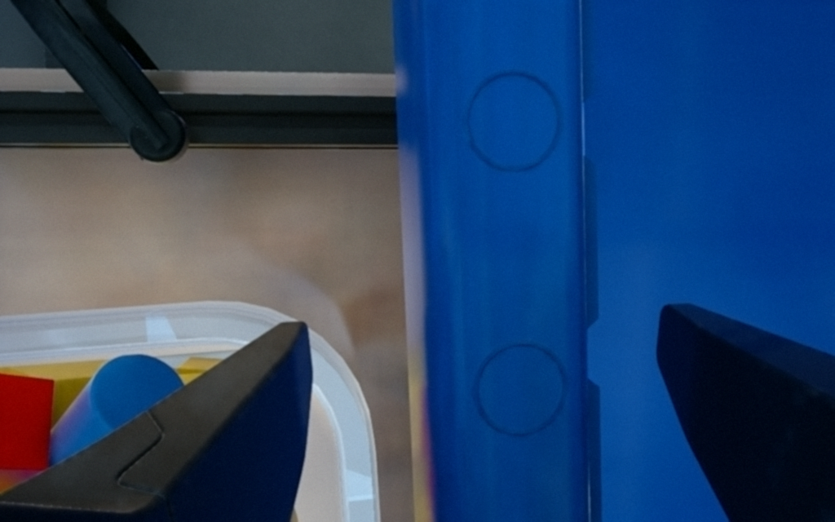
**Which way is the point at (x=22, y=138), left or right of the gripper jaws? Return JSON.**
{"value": "left"}

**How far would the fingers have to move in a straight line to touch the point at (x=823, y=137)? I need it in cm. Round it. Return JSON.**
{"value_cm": 26}

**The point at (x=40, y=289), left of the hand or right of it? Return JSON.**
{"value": "left"}

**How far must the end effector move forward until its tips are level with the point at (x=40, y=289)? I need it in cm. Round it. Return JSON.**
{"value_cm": 16}

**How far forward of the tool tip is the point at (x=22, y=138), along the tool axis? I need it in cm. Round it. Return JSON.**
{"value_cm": 17}

